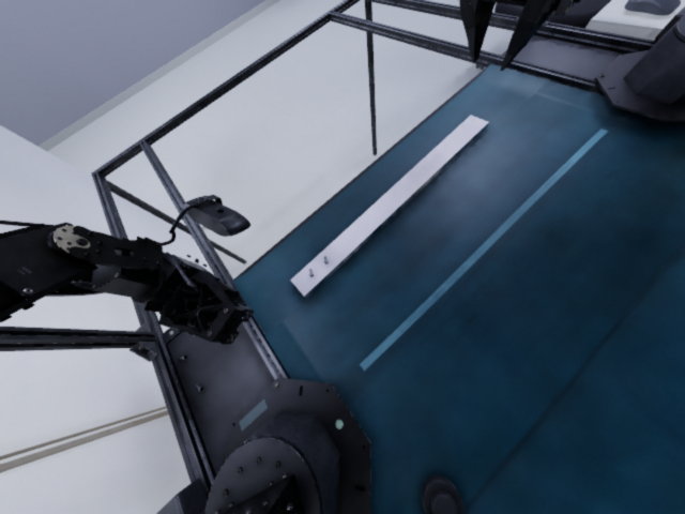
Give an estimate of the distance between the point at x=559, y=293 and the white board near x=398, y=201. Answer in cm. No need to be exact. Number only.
29
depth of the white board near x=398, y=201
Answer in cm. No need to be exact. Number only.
41
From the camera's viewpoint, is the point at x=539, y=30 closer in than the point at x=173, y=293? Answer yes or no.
No.
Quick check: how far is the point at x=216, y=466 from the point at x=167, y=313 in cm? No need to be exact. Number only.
27
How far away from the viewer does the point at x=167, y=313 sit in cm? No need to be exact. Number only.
22
